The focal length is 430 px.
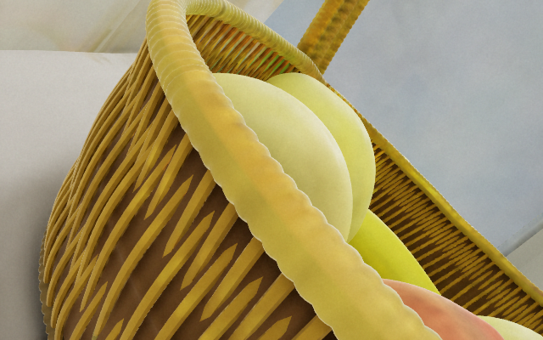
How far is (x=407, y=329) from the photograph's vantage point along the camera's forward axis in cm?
4.6

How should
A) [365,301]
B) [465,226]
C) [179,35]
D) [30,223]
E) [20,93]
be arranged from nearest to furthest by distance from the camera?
[365,301], [179,35], [30,223], [20,93], [465,226]

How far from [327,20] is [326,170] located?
0.134 meters

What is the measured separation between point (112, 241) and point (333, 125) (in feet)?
0.363

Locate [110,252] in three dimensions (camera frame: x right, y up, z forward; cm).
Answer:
(-3.0, -1.6, 8.1)

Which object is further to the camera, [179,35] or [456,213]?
[456,213]

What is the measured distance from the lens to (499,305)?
266 millimetres

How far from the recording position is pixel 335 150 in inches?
4.32

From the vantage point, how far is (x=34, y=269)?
11.6 cm

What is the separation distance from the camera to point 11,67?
18.0 cm

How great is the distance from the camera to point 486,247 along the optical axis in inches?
10.96

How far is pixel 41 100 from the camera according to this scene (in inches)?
7.01

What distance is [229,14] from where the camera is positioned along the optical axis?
0.151 m

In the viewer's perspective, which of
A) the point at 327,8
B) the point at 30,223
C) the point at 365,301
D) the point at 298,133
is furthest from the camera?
the point at 327,8

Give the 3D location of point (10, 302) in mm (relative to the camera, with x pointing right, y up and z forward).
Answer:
(-63, -32, 104)

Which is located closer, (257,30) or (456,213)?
(257,30)

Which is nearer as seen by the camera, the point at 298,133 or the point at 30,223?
the point at 298,133

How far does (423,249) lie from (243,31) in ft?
0.661

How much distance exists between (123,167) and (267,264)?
0.039 meters

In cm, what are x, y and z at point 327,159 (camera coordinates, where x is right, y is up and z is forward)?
(1.3, 0.3, 10.4)

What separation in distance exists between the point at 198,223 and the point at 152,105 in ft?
0.083

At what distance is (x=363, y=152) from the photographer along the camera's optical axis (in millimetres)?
178
